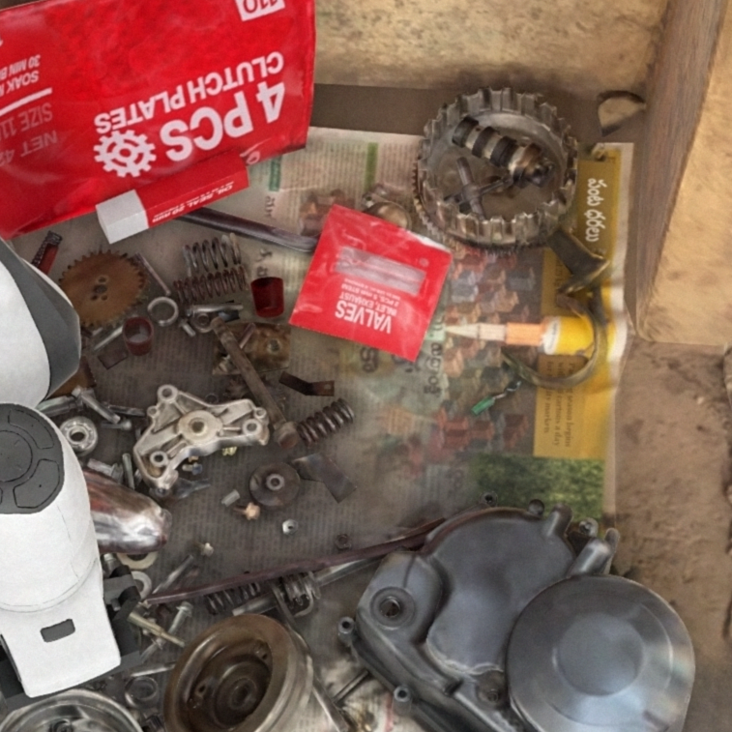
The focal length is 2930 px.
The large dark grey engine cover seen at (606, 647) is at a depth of 197 centimetres.
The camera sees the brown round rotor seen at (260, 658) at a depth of 201 centimetres.
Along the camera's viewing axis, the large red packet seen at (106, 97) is 210 centimetres out.
